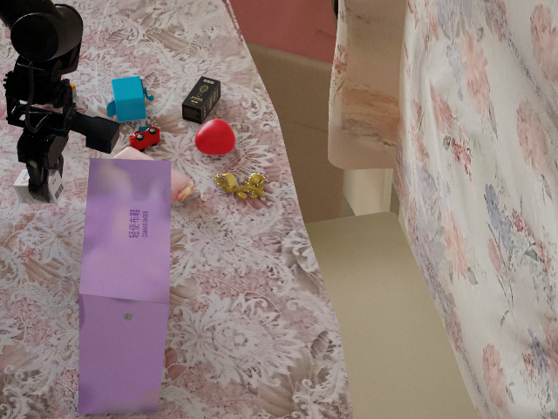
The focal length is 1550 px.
The blue pencil sharpener located at (x=130, y=91) is at a depth of 9 ft.
The distance from the camera to the black carton located at (x=199, y=104) is 9 ft.
From the look of it, the purple shoe box located at (x=111, y=230) is 7 ft from the camera.
From the viewpoint of this photo, the point at (x=327, y=57) is 11 ft away.
The blue pencil sharpener located at (x=130, y=91) lies at a distance from the gold ornament located at (x=229, y=177) of about 1 ft.
